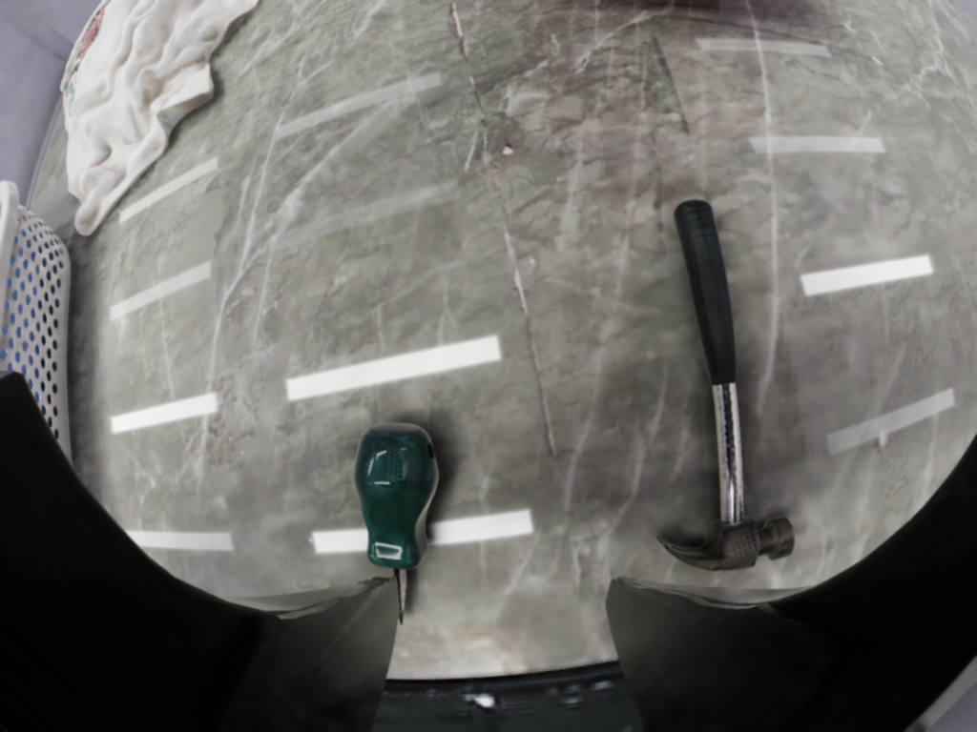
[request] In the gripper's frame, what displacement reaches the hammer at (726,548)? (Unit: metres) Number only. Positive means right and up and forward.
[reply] [0.095, -0.038, 0.041]
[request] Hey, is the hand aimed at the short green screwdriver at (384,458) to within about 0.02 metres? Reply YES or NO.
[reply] NO
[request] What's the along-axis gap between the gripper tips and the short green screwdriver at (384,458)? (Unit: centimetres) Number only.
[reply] 6.1
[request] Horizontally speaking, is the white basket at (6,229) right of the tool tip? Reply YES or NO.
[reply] NO
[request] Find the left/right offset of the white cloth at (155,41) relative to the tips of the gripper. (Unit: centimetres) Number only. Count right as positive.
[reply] -26.5
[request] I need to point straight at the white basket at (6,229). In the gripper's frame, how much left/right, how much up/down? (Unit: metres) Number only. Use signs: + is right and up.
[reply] [-0.332, 0.118]
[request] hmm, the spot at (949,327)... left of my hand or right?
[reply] right
